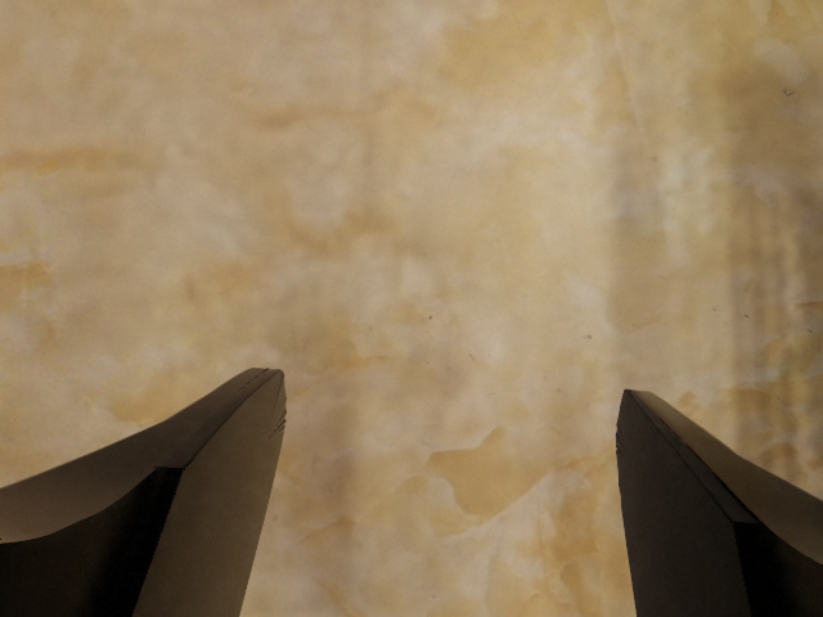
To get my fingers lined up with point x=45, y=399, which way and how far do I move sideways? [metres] Left 0.153m
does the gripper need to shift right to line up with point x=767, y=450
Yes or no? Yes
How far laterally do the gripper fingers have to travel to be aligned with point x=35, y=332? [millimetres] Left 163mm
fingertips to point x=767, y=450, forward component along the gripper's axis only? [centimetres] 7.5cm
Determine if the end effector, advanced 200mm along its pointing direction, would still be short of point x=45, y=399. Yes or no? No
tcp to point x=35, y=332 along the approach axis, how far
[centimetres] 10.7cm
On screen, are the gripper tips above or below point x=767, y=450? Above
